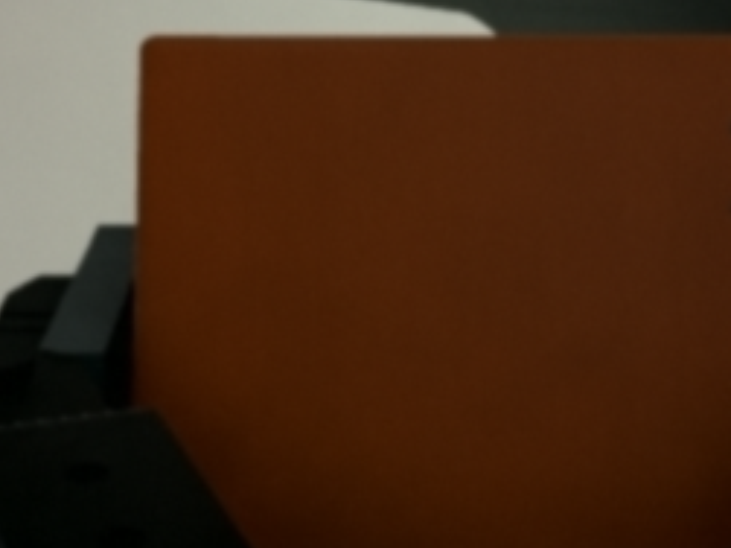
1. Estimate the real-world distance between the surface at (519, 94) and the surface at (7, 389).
44 millimeters
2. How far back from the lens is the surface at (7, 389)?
141 millimeters
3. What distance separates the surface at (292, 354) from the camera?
150 millimeters
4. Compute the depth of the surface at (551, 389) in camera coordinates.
150 millimeters
